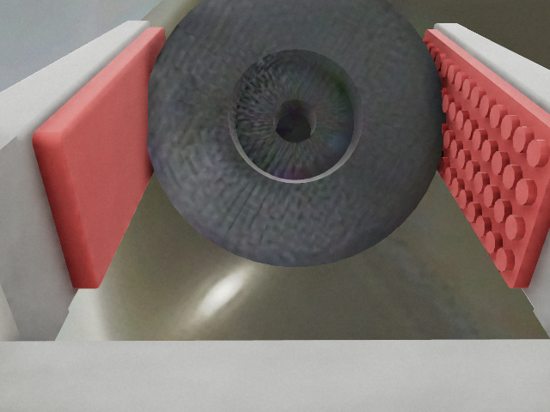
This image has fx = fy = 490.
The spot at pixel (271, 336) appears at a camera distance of 15.4 centimeters.
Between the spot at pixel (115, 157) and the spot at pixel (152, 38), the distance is 3.2 centimeters.
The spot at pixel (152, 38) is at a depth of 9.0 centimeters.
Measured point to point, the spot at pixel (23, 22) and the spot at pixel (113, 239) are 9.5 centimeters apart.
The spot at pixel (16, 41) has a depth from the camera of 13.3 centimeters.
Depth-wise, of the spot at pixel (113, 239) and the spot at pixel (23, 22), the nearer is the spot at pixel (113, 239).
